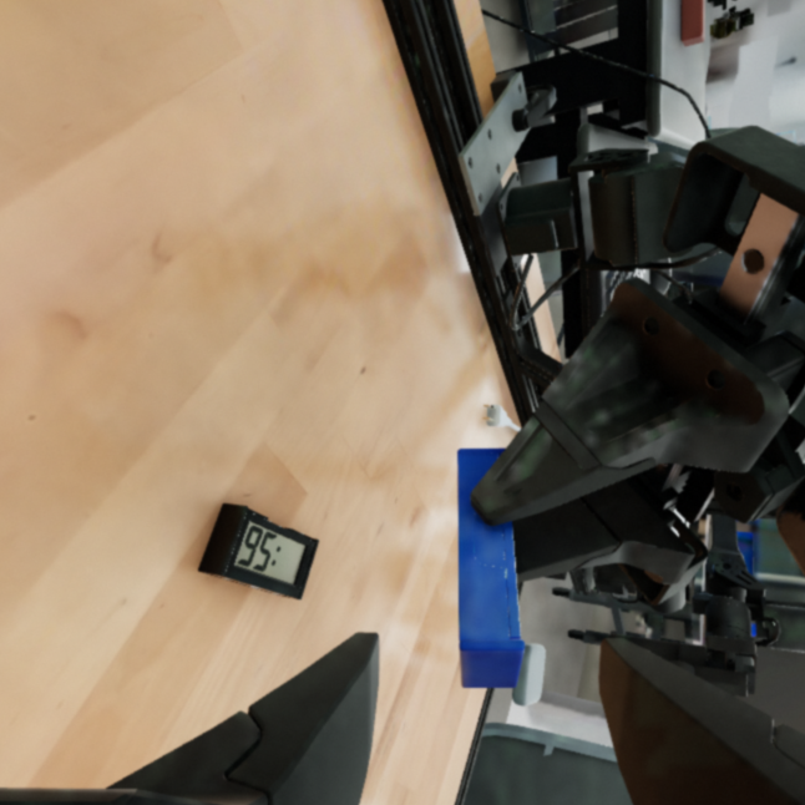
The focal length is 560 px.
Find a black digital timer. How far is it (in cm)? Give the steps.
Position in the image: (236, 535)
Endpoints: (249, 586), (269, 521)
Size in the image = sqrt((269 - 249)**2 + (586 - 521)**2) = 68 px
Physical size ~ 3.2 cm
Distance from the camera = focal length * physical size / size in the image = 560 * 3.2 / 68 = 26.4 cm
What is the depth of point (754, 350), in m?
0.143
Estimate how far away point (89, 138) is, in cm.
21.1
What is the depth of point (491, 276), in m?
0.515
